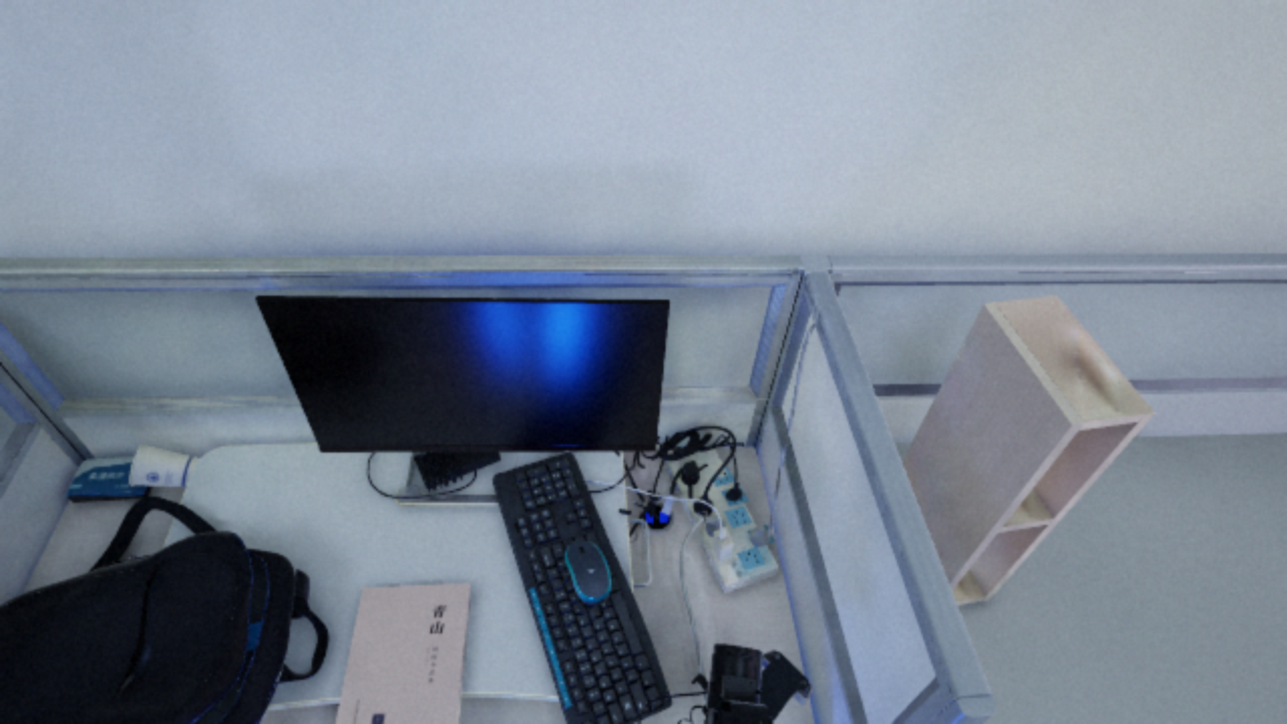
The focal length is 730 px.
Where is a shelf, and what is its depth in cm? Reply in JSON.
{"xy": [976, 445], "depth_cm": 102.9}
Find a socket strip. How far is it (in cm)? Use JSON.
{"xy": [726, 552], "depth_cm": 120.6}
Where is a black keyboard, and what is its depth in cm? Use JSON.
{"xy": [594, 670], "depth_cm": 104.3}
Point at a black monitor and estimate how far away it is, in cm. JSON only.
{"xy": [437, 399], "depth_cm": 111.1}
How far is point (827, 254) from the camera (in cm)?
114.5
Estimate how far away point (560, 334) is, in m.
1.027
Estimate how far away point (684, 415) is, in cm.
133.7
